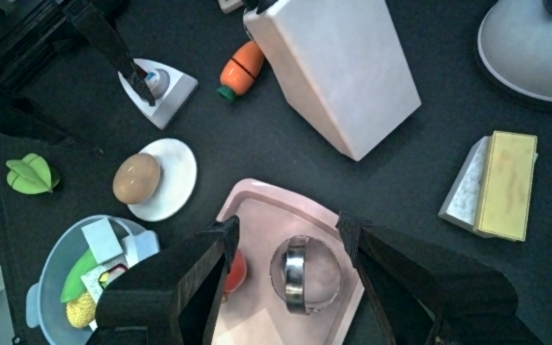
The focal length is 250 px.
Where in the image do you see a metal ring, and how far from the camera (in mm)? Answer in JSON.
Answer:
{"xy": [292, 295], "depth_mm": 155}

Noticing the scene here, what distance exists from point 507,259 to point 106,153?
1.464ft

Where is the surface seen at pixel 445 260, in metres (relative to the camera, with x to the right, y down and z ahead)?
(0.052, 0.027, 0.076)

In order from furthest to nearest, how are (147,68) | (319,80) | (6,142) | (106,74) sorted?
(6,142), (106,74), (147,68), (319,80)

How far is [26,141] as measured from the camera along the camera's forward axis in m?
0.405

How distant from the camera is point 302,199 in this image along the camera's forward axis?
0.770ft

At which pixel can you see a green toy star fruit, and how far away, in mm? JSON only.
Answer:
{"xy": [26, 159], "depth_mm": 340}

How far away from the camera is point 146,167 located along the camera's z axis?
272 mm

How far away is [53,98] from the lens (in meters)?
0.414

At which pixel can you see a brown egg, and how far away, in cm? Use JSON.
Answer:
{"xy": [139, 170], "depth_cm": 26.7}

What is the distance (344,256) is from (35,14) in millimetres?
301

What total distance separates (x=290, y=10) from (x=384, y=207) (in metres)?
0.172

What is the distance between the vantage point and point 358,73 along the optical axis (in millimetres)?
180

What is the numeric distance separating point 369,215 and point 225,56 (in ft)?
0.866

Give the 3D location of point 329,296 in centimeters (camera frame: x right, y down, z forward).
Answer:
(4.6, 10.6, 21.5)

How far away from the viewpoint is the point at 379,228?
4.42 inches

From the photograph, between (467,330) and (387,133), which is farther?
(387,133)

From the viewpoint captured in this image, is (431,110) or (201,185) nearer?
(431,110)

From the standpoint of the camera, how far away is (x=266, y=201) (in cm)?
25.2

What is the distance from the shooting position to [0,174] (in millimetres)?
401
